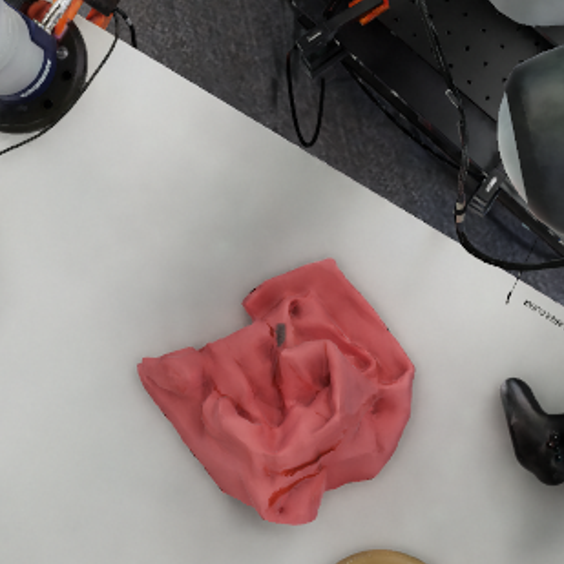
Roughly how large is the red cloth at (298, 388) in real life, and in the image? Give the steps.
Real size ≈ 24.3 cm
Endpoints: (199, 460), (386, 327)
Size in the image = √((386 − 199)² + (460 − 327)²) = 229 px
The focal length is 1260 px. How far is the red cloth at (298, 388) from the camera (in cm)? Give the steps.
Distance = focal length × real size / size in the image = 1260 × 24.3 / 229 = 133.7 cm
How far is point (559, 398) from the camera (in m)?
1.319
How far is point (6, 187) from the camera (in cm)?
144.6
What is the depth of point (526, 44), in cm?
131.5
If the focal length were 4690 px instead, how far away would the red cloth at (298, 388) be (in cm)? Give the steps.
Distance = focal length × real size / size in the image = 4690 × 24.3 / 229 = 497.7 cm
